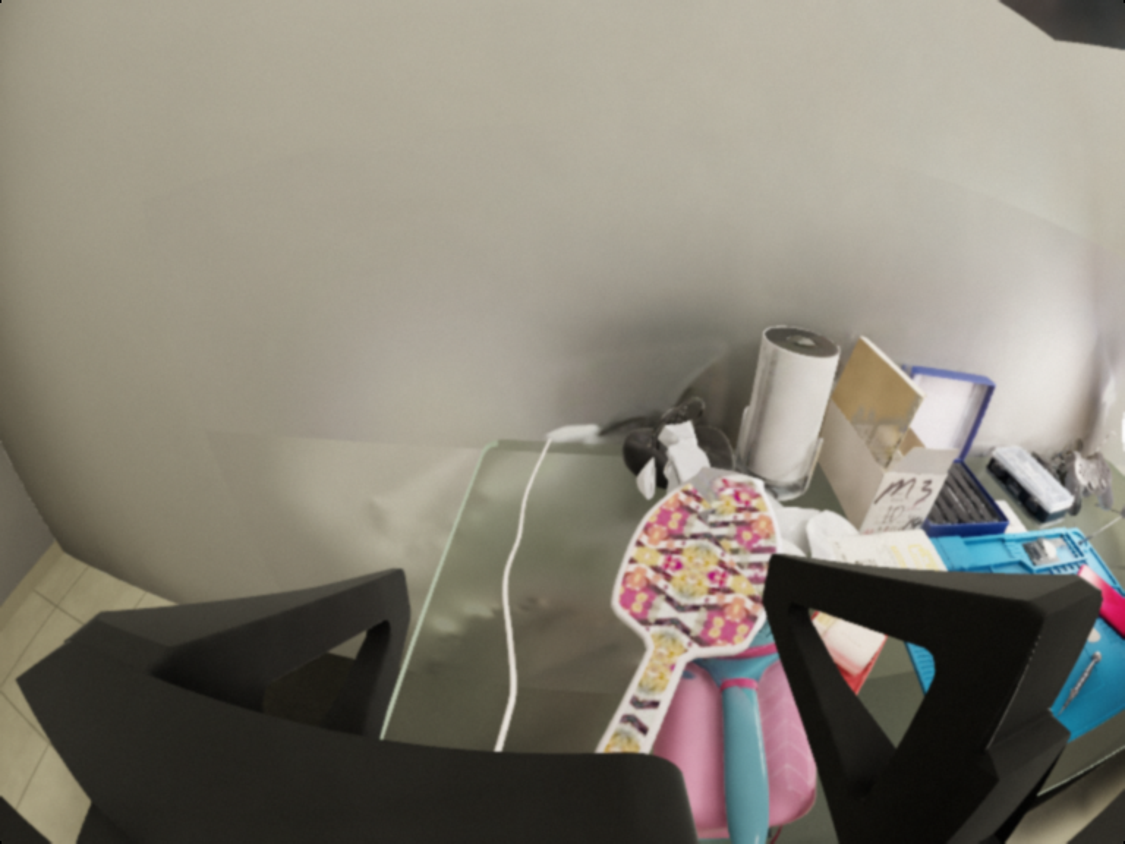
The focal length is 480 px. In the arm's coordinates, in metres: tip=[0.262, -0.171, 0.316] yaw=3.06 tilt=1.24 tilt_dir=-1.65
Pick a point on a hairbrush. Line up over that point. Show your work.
Hairbrush: pixel (703, 544)
Where the gripper would land: (572, 825)
Gap right in the image ≈ 0.081 m
Gap up in the image ≈ 0.129 m
Image right, in the arm's axes = (cos(yaw), sin(yaw)) = (cos(3.06), sin(3.06)) = (-0.997, 0.082)
Image up, in the arm's axes = (-sin(yaw), cos(yaw)) = (-0.082, -0.997)
Move = gap right × image right + gap up × image up = 0.081 × (-0.997, 0.082) + 0.129 × (-0.082, -0.997) = (-0.091, -0.122) m
Goal = tip + move = (0.262, -0.171) + (-0.091, -0.122) = (0.171, -0.293) m
Distance to move = √((-0.091)² + (-0.122)²) = 0.152 m
Lined up before moving (within 0.02 m)? 0.152 ≥ 0.02, so no
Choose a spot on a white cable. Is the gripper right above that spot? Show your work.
White cable: pixel (506, 576)
Where the gripper would land: (572, 825)
Gap right in the image ≈ -0.063 m
Gap up in the image ≈ 0.242 m
Image right, in the arm's axes = (cos(yaw), sin(yaw)) = (cos(3.06), sin(3.06)) = (-0.997, 0.082)
Image up, in the arm's axes = (-sin(yaw), cos(yaw)) = (-0.082, -0.997)
Move = gap right × image right + gap up × image up = -0.063 × (-0.997, 0.082) + 0.242 × (-0.082, -0.997) = (0.043, -0.246) m
Goal = tip + move = (0.262, -0.171) + (0.043, -0.246) = (0.305, -0.417) m
Distance to move = √(0.043² + (-0.246)²) = 0.250 m
Lined up (within 0.02 m)? 0.250 ≥ 0.02, so no
